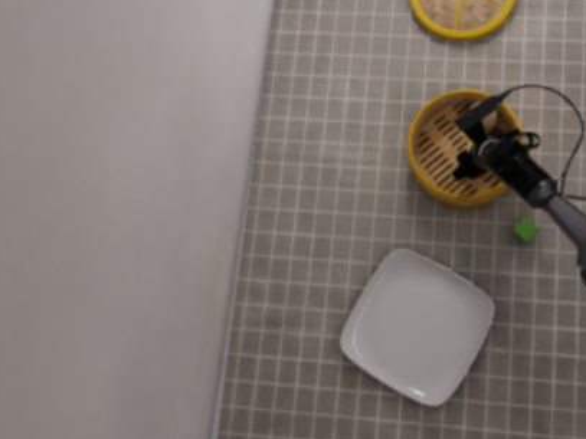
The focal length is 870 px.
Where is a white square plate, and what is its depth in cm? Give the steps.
Pixel: (412, 321)
Opposite edges: (384, 382), (451, 270)
Span in pixels = √((451 − 384)² + (382 − 270)²) = 131 px
True span ≈ 23.9 cm
Depth = focal length × true span / span in pixels = 870 × 23.9 / 131 = 158.7 cm
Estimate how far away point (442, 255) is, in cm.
165.2
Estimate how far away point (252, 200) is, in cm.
172.8
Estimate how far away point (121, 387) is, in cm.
121.9
